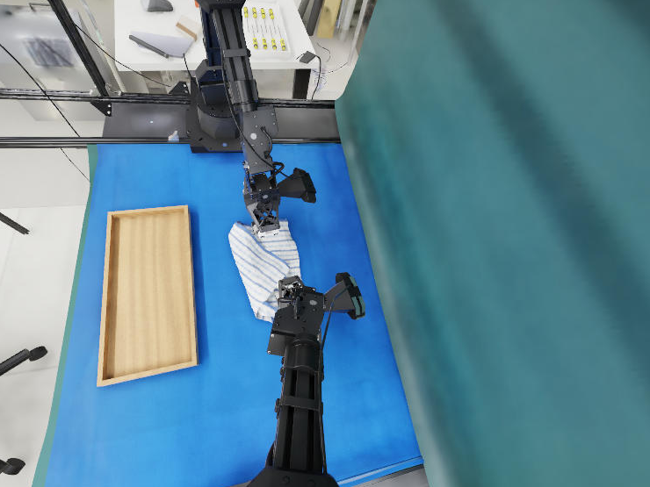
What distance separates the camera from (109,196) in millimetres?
700

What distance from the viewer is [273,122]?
1.682 ft

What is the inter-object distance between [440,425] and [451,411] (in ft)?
0.164

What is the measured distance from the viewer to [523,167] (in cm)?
39.0

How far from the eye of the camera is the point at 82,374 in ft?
1.783

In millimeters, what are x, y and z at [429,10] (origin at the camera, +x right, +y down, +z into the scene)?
(196, -437, 543)

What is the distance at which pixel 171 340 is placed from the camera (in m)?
0.589

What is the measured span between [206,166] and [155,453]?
65.2 centimetres

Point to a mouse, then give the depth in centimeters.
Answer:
(147,4), 111.2 centimeters

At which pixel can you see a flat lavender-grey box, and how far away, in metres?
(162, 44), 1.063 metres

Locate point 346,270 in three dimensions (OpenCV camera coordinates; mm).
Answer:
(55, 70, 740)

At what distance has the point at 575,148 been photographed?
328mm

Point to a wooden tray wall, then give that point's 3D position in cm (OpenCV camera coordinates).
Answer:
(163,369), at (-31.0, 24.4, 55.1)

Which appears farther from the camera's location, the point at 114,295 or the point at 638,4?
the point at 114,295

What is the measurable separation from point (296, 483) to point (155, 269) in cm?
57.0

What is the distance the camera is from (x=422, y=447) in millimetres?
590

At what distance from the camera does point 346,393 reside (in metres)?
0.620

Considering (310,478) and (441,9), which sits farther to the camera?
(441,9)

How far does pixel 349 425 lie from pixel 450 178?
0.528 metres
